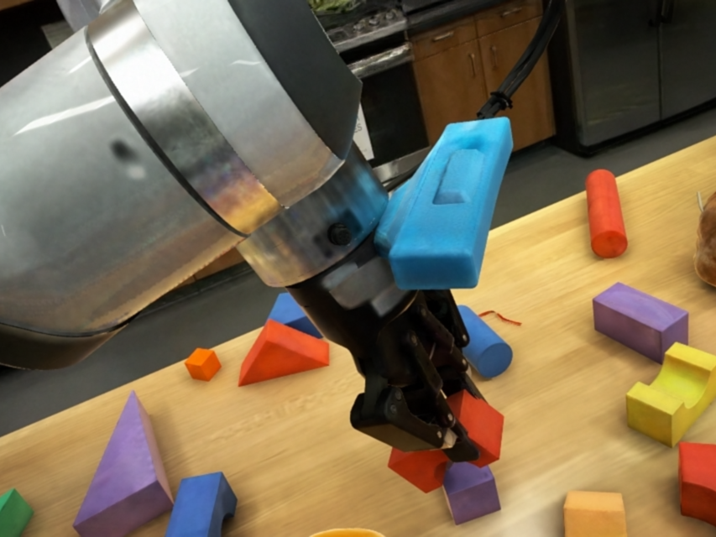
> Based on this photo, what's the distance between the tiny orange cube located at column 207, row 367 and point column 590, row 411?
Estimated: 40.5cm.
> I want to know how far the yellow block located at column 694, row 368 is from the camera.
Maybe 49.6cm.
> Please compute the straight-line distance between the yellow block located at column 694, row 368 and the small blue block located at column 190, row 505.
My estimate is 42.1cm.
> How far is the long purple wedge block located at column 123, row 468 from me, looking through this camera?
56.4cm.
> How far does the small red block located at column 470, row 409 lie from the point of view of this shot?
Looks like 41.5cm.
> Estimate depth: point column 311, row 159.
About 21.6cm from the camera.
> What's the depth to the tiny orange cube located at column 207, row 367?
Its depth is about 70.1cm.
